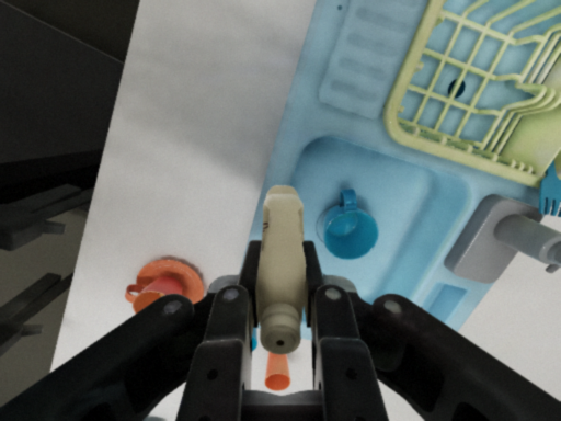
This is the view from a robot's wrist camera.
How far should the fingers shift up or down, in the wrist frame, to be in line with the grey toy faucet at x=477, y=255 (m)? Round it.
Down 0.05 metres.

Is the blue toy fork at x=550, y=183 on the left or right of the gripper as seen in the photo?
Right.

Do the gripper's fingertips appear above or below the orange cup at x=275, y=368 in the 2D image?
Above.

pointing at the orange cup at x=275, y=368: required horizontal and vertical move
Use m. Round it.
Left 0.01 metres and down 0.29 metres.

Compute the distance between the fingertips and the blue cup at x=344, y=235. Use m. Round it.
0.19 metres.

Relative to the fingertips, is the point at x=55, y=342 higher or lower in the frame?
Lower.

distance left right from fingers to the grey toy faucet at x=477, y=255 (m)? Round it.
Right 0.18 metres.

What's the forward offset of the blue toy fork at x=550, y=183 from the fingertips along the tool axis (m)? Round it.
0.08 metres.

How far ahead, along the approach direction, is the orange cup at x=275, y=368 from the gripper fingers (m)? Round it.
0.14 metres.

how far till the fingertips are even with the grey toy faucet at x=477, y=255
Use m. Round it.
0.08 metres.

